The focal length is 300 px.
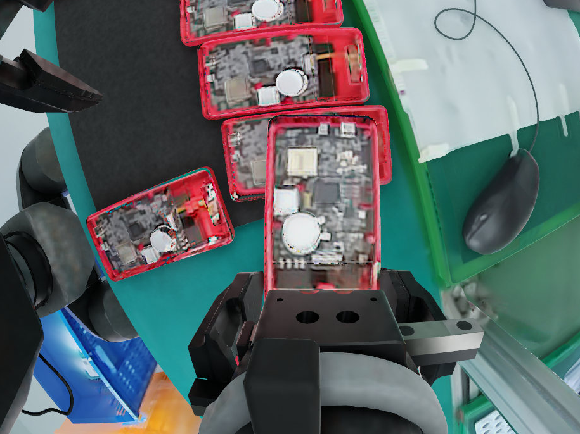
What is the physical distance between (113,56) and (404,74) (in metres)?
0.246

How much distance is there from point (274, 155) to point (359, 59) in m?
0.117

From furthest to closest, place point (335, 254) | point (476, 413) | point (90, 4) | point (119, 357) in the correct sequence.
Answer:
1. point (119, 357)
2. point (476, 413)
3. point (90, 4)
4. point (335, 254)

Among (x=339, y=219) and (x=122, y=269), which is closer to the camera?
(x=339, y=219)

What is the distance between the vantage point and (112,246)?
236 millimetres

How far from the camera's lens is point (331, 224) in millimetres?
165

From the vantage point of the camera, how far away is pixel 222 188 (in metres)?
0.239

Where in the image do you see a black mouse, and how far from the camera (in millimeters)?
(492, 207), 207 millimeters

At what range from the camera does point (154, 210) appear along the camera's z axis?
0.758 ft

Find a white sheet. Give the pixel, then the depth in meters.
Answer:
(465, 90), 0.207 meters

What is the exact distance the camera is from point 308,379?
1.27 inches

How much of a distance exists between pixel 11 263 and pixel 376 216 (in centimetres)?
31.7

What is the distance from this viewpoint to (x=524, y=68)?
201mm

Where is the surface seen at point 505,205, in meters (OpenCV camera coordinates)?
(0.175, -0.011, 0.201)

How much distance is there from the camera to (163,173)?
0.769 ft

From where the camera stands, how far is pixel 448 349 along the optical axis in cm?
7.6

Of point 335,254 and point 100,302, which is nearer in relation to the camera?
point 335,254

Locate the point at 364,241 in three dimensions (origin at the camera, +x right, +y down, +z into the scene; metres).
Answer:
(0.041, 0.013, 0.163)

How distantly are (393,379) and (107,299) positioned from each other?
0.396 metres
